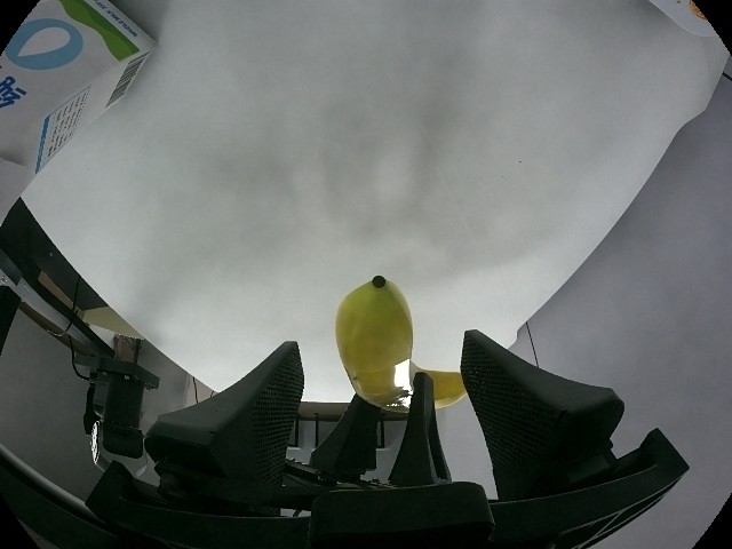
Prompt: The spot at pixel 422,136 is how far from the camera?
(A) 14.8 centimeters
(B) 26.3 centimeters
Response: A

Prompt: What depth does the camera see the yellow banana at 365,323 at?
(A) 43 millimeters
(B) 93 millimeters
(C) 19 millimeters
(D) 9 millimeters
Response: B

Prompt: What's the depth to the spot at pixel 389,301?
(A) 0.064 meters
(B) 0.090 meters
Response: B

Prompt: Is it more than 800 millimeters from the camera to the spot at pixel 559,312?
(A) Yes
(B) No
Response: B

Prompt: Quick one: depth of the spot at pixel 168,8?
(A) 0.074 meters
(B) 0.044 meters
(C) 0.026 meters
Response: A

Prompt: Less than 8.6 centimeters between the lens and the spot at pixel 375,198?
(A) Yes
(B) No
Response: B

